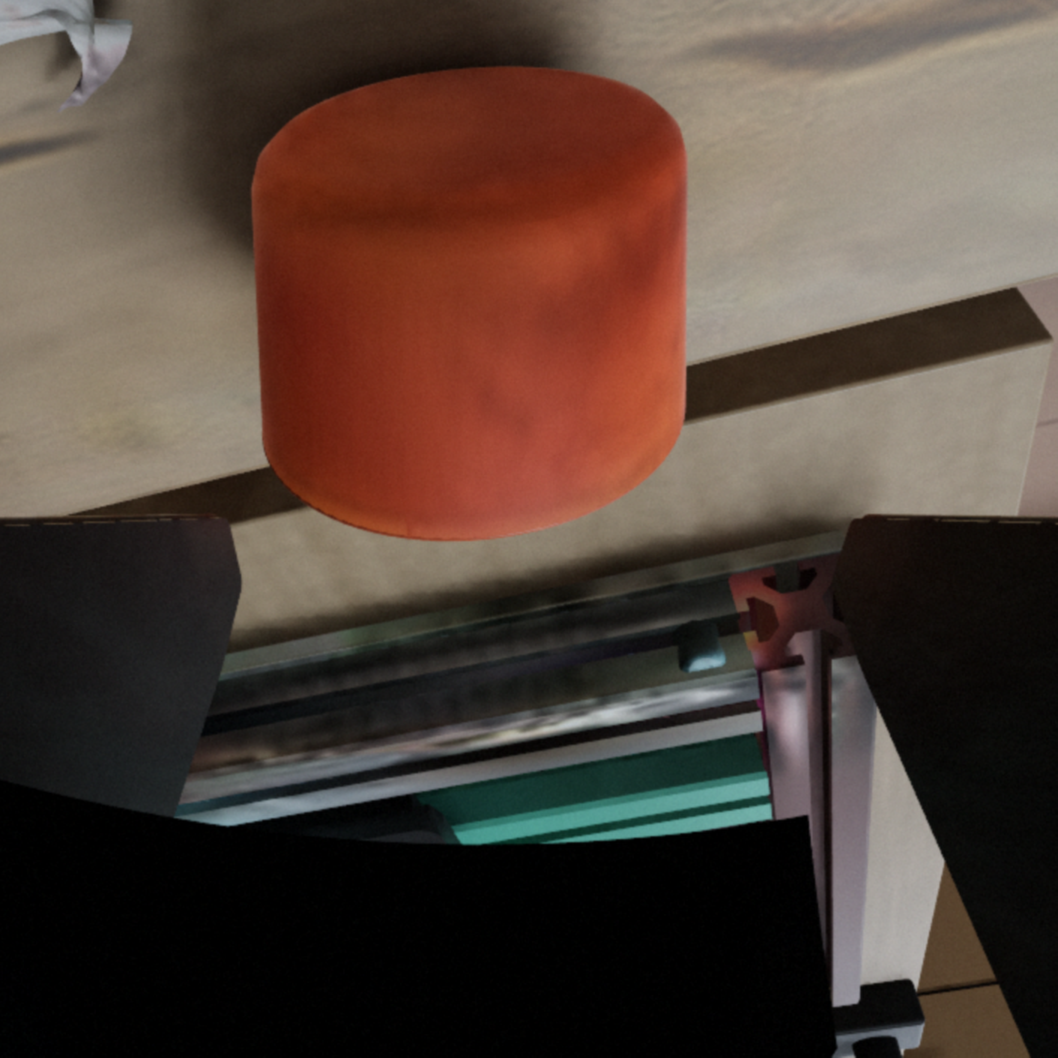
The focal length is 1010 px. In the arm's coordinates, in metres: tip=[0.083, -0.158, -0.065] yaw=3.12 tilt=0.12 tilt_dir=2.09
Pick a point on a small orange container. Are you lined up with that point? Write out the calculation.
Small orange container: at (493, 219)
Going straight down, the gripper lands at: (523, 425)
Error right in the picture ≈ -0.004 m
Error up in the picture ≈ 0.028 m
Picture right, in the arm's axes = (cos(yaw), sin(yaw)) = (cos(3.12), sin(3.12)) = (-1.000, 0.022)
Picture up, in the arm's axes = (-sin(yaw), cos(yaw)) = (-0.022, -1.000)
Move = error right × picture right + error up × picture up = -0.004 × (-1.000, 0.022) + 0.028 × (-0.022, -1.000) = (0.003, -0.028) m
New position = tip + move = (0.083, -0.158) + (0.003, -0.028) = (0.086, -0.186) m
Distance to move = √(0.003² + (-0.028)²) = 0.028 m
Lined up (within 0.02 m)? 0.028 ≥ 0.02, so no
